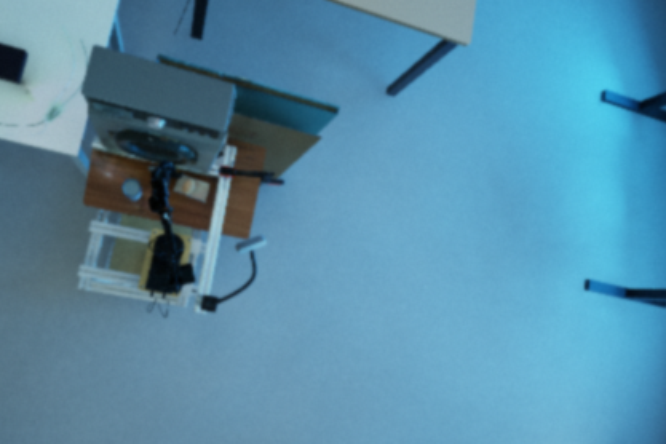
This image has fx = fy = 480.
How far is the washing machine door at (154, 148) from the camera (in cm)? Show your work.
True size: about 26.5 cm
Edges: (111, 137), (197, 159)
Size in pixels = sqrt((197 - 111)^2 + (159 - 137)^2) = 89 px
Distance from the camera = focal length * true size / size in pixels = 480 * 26.5 / 89 = 142.9 cm
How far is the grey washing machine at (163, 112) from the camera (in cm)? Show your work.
True size: about 39.0 cm
Edges: (81, 90), (228, 131)
Size in pixels = sqrt((228 - 81)^2 + (131 - 90)^2) = 153 px
Distance from the camera = focal length * true size / size in pixels = 480 * 39.0 / 153 = 122.4 cm
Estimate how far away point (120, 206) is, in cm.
169.5
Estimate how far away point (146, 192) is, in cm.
172.3
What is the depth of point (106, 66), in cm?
125.9
